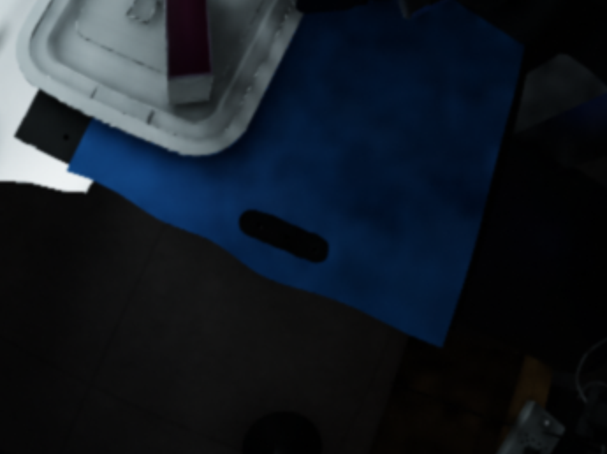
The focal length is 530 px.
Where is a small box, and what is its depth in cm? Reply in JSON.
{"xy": [196, 30], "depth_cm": 41.5}
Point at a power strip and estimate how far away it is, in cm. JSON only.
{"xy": [528, 442], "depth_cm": 72.9}
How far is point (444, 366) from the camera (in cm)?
101.5
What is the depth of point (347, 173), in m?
0.485
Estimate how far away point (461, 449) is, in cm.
82.8
